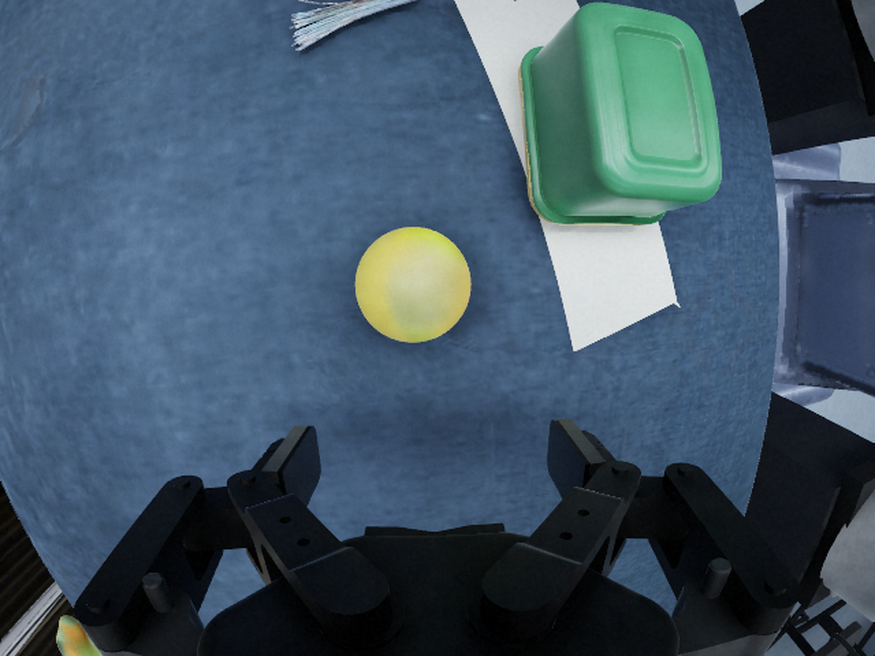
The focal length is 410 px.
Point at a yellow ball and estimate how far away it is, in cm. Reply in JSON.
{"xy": [414, 299], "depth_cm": 15.5}
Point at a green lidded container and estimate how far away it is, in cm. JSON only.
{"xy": [622, 160], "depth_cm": 12.0}
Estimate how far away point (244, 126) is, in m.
0.186
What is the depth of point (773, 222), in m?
0.198
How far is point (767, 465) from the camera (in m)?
0.358
